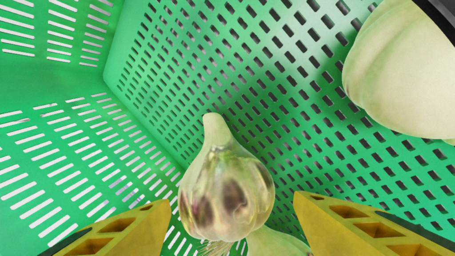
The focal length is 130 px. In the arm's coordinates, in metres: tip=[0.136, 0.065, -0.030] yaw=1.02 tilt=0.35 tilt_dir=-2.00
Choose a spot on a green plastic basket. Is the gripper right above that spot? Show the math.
Green plastic basket: pixel (19, 73)
Spot straight below the gripper: (243, 169)
Offset right in the image ~ -0.158 m
Offset up in the image ~ 0.089 m
Image right, in the arm's axes = (cos(yaw), sin(yaw)) = (cos(1.02), sin(1.02)) = (0.523, 0.852)
Image up, in the arm's axes = (-sin(yaw), cos(yaw)) = (-0.852, 0.523)
Move = offset right * image right + offset up * image up = -0.158 * (0.523, 0.852) + 0.089 * (-0.852, 0.523) = (-0.158, -0.088) m
Target = tip + move = (0.136, 0.065) + (-0.158, -0.088) = (-0.022, -0.023) m
Length of the move = sqrt((-0.158)**2 + (-0.088)**2) = 0.181 m
Lined up (within 0.02 m)? 0.181 >= 0.02, so no
